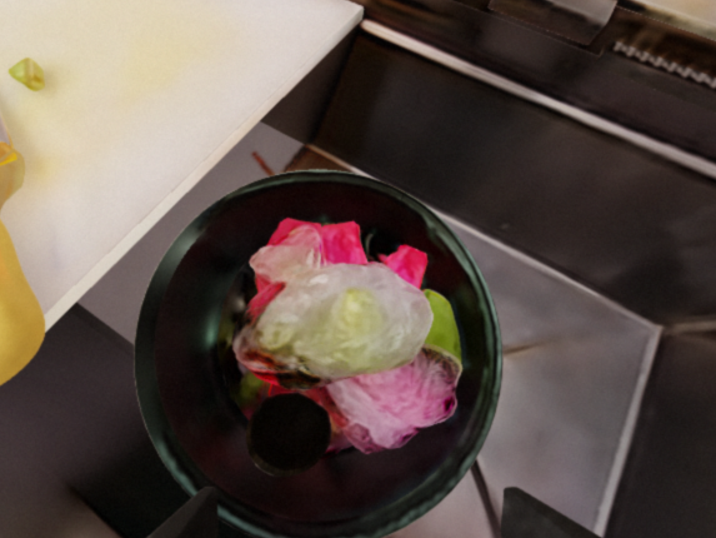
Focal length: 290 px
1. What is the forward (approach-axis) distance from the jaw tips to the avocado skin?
154 mm
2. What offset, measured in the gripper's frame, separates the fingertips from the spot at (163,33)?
120 mm left, 207 mm up and 155 mm forward
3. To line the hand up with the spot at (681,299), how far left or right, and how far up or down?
341 mm right and 4 mm up
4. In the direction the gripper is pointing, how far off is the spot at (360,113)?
259 mm
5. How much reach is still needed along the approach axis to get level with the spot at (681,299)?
208 mm
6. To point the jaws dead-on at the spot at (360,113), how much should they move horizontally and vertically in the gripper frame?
32 mm right and 194 mm up
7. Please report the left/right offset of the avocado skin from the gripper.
27 mm left
